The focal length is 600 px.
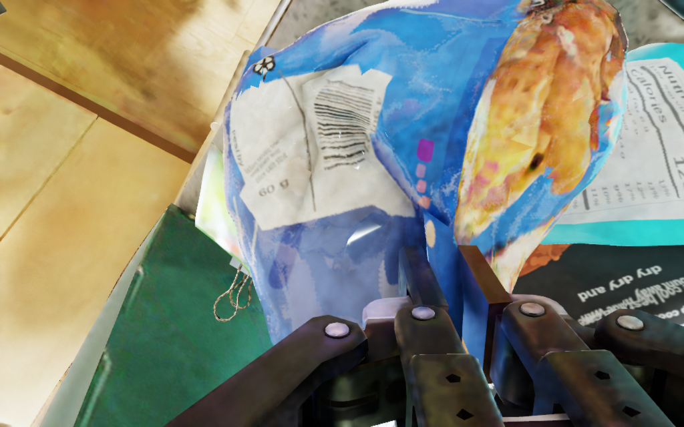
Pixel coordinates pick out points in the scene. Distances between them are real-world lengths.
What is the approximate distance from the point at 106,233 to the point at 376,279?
3.211ft

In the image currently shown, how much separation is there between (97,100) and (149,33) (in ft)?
0.733

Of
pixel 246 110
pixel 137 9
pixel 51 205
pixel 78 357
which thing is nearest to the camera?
pixel 246 110

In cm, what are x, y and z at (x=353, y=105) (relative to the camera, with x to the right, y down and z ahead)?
(0.3, -2.9, 15.8)

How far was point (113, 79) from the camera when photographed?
1342mm

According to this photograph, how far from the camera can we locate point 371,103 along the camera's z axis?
15.6 centimetres

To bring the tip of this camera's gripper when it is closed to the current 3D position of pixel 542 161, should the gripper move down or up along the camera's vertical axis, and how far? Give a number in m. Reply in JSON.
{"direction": "up", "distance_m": 0.035}

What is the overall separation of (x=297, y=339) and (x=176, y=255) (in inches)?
12.67

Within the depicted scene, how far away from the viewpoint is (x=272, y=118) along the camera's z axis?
0.560ft

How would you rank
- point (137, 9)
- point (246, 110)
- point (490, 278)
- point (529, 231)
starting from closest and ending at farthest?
point (490, 278)
point (246, 110)
point (529, 231)
point (137, 9)

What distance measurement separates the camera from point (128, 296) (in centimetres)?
37.1

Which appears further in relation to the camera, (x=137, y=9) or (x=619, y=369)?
(x=137, y=9)

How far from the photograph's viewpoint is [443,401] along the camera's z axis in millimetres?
89

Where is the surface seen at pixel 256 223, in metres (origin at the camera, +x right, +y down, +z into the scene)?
(-0.027, 0.003, 0.190)

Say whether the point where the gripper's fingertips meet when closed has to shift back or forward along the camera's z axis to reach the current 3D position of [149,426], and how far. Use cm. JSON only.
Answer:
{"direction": "forward", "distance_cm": 14.9}

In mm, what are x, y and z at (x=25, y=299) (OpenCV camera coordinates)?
(-473, 129, 889)

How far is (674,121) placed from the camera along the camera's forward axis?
27.3cm

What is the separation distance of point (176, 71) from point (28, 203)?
46.1 cm

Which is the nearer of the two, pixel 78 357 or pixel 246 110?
pixel 246 110

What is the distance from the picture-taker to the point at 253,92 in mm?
177

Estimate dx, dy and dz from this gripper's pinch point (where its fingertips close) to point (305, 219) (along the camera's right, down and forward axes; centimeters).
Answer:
(-3.8, -1.7, 1.0)

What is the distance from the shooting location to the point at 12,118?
1116 mm

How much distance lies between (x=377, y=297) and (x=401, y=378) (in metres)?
0.061

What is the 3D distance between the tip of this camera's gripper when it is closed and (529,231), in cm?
4.6

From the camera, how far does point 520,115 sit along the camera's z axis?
0.177m

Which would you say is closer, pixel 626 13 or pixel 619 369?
pixel 619 369

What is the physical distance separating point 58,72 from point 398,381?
1.422 meters
